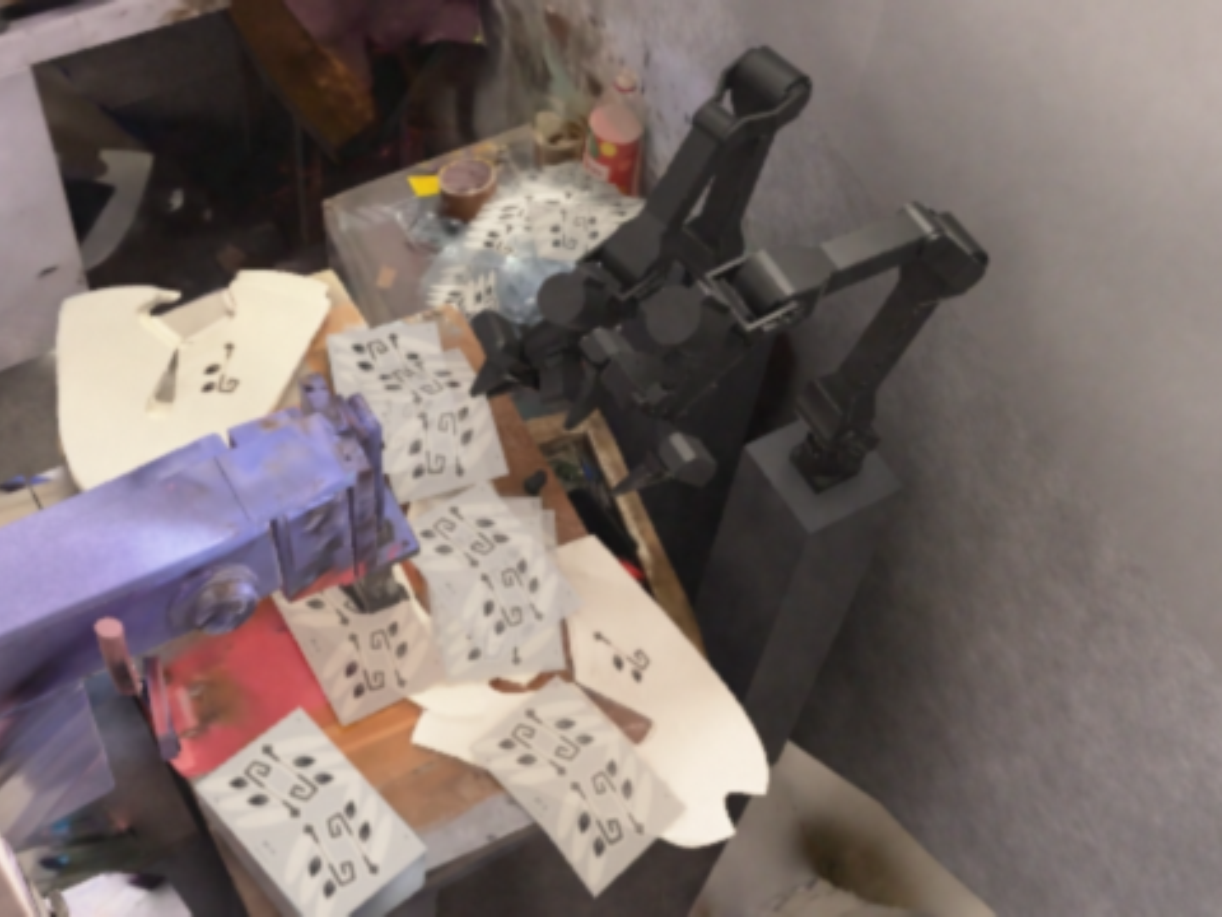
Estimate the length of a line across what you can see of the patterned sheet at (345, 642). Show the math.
True span ~ 13.5 cm
Edge pixels: (308, 663), (412, 607)
Span in the image = sqrt((412 - 308)**2 + (663 - 607)**2) = 118 px
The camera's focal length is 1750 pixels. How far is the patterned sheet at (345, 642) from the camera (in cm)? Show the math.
Distance from the camera = focal length * true span / span in the image = 1750 * 13.5 / 118 = 200.2 cm
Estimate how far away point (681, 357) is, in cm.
169.7
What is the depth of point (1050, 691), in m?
2.102
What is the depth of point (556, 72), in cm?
291.3
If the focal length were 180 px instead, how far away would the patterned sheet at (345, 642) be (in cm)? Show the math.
Distance from the camera = focal length * true span / span in the image = 180 * 13.5 / 118 = 20.6 cm
